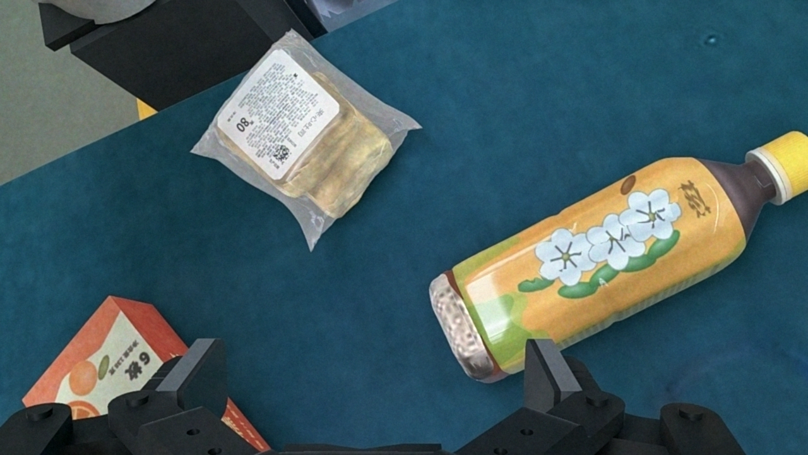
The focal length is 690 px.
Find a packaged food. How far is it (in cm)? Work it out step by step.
Position in the image: (293, 150)
Edges: (239, 84), (366, 188)
Span in the image = sqrt((366 - 239)**2 + (188 - 84)**2) = 164 px
Real span ~ 10.9 cm
Depth = focal length * real span / span in the image = 690 * 10.9 / 164 = 45.9 cm
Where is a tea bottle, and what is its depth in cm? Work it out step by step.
Position in the image: (620, 238)
Edges: (446, 337), (776, 172)
Span in the image = sqrt((776 - 446)**2 + (337 - 172)**2) = 369 px
Real span ~ 18.6 cm
Depth = focal length * real span / span in the image = 690 * 18.6 / 369 = 34.8 cm
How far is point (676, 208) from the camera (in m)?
0.335
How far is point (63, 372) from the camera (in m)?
0.430
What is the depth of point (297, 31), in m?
0.758
